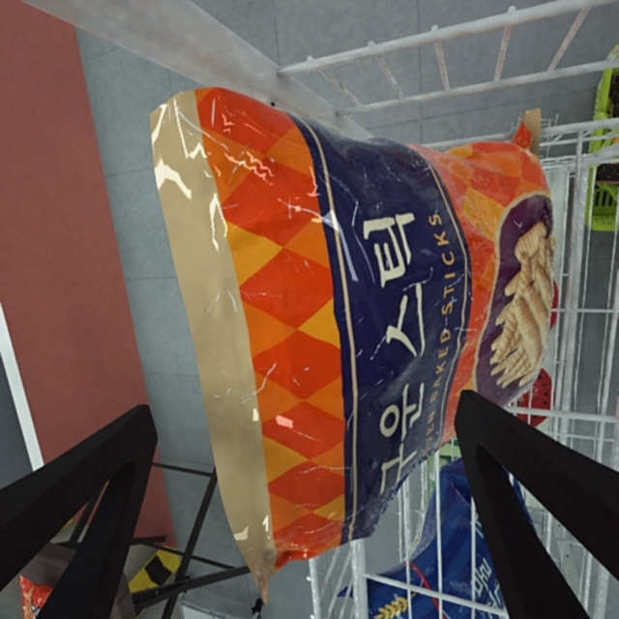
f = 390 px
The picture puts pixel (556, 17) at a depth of 88.4 cm.
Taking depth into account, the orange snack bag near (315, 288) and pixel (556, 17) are 115.6 cm apart.
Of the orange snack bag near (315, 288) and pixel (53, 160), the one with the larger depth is pixel (53, 160).
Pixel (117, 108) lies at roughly 137.1 cm from the camera.
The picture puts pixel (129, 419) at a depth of 10.0 cm.
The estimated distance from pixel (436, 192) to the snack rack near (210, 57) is 8.2 cm.
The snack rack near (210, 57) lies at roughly 11.9 cm from the camera.
